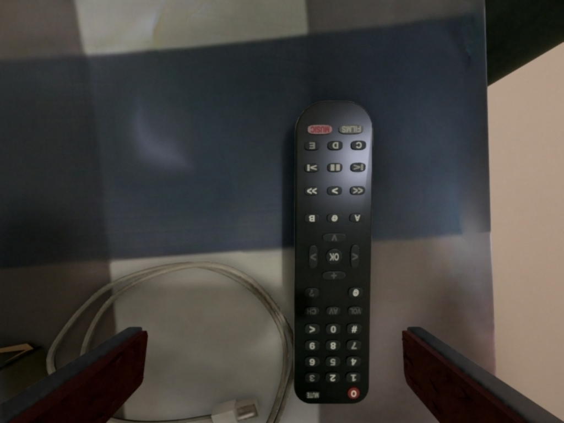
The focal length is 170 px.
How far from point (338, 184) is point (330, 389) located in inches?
5.72

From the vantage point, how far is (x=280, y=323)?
5.31 inches

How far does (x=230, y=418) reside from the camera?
13.6 centimetres

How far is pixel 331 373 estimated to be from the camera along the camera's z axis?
0.120m

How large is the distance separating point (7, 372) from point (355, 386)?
0.249 meters

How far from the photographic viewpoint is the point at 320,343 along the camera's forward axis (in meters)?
0.120

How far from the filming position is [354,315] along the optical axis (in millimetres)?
118

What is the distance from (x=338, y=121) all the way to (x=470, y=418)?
126mm

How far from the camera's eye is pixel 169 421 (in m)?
0.142

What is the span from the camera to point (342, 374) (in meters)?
0.121

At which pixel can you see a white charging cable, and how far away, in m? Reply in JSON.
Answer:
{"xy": [50, 369], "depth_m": 0.138}

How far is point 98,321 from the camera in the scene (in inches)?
5.36

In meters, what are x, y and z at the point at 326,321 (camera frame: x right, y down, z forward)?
(0.031, 0.076, 0.119)

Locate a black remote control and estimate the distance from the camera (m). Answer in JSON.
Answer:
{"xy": [319, 369], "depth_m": 0.121}

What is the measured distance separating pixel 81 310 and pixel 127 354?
14.4 centimetres

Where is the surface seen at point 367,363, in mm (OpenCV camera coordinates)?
(60, 107, 121)

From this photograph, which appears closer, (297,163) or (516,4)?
(297,163)

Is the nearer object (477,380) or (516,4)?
(477,380)

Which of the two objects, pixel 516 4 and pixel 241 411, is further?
pixel 516 4
